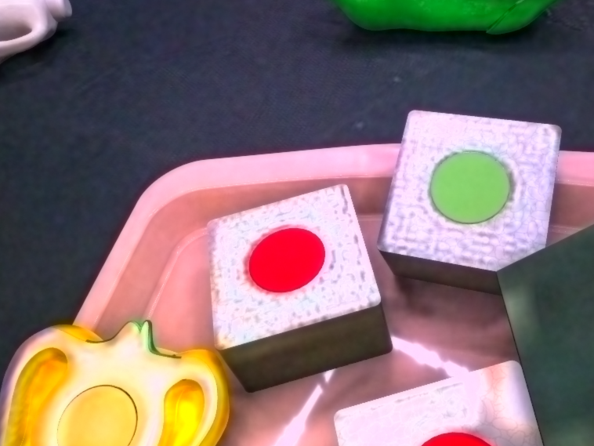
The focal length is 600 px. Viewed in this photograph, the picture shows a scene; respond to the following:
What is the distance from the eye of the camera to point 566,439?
91 mm

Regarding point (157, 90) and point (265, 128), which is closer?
point (265, 128)

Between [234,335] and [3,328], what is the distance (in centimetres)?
8.6

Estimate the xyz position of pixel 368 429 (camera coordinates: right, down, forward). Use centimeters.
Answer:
(1.3, 3.8, 11.2)

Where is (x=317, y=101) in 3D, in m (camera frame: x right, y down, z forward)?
(0.008, -0.044, 0.215)

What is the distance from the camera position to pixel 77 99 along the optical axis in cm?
24.9

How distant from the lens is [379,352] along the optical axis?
143 millimetres

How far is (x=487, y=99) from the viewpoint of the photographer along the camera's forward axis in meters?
0.195

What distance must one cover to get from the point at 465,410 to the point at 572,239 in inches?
1.44

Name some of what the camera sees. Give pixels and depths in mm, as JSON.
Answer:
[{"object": "block", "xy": [272, 305], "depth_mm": 134}]

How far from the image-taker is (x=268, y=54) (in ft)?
0.789

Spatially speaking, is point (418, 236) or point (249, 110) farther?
point (249, 110)

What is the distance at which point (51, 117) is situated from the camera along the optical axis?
9.67 inches

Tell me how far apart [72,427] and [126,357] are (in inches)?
0.64

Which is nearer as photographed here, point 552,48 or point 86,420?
point 86,420

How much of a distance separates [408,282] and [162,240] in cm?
7.2

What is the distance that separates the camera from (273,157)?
0.181 m

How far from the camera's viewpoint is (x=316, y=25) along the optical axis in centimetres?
24.6
